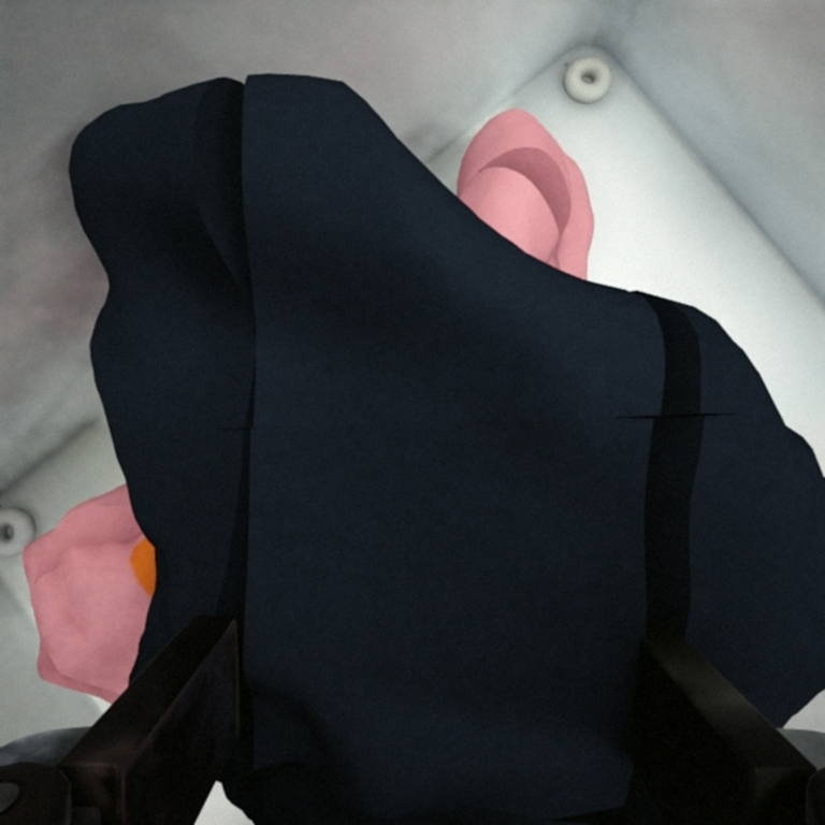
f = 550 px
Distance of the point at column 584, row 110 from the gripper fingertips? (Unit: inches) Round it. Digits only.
10
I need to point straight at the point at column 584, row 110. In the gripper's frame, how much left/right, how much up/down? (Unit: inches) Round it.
3 right; 7 up
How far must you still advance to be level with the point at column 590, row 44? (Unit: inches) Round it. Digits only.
6
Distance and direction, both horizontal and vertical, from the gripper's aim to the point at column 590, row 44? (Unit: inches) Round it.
3 right; 8 up
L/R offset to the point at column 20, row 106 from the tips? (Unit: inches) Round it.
3 left
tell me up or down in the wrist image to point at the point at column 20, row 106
up
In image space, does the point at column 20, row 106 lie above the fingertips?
yes
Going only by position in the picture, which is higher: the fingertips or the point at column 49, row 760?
the fingertips
